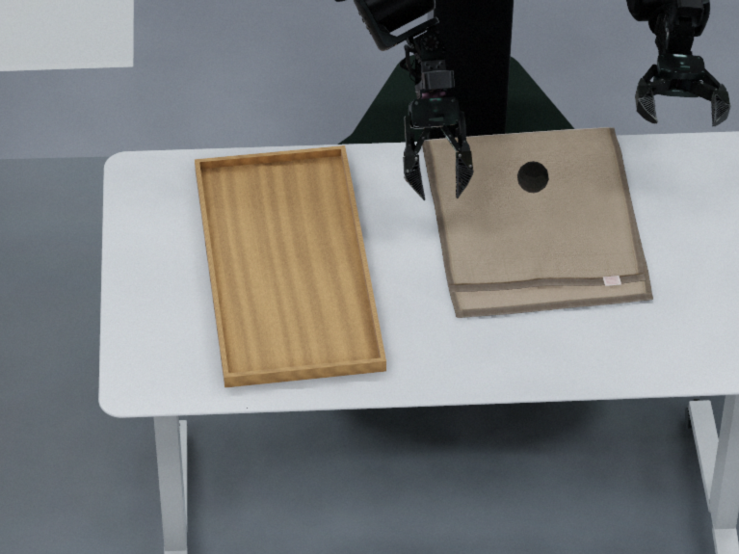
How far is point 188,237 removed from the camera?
4.526m

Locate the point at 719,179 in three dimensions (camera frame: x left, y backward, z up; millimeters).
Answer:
(-601, -4627, 167)

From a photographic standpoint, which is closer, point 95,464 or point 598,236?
point 598,236

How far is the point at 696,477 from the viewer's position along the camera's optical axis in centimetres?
519.9

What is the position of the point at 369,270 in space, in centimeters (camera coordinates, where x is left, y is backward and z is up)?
(0.0, -447.6, 1.1)

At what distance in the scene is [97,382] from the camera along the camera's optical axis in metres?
5.339

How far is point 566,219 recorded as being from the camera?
4.553 m

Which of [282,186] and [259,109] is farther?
[259,109]

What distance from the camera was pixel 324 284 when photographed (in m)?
4.442

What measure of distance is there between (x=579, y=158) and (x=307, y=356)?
654 mm

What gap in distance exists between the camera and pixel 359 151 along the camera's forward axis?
4669mm

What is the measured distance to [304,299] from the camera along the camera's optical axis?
4.419 meters

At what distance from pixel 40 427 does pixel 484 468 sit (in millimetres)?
867

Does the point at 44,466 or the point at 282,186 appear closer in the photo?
the point at 282,186

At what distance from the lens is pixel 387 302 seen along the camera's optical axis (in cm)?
442.7

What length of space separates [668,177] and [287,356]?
2.523ft

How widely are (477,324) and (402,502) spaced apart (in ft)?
2.758

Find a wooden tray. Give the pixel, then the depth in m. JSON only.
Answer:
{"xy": [339, 369], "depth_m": 4.304}
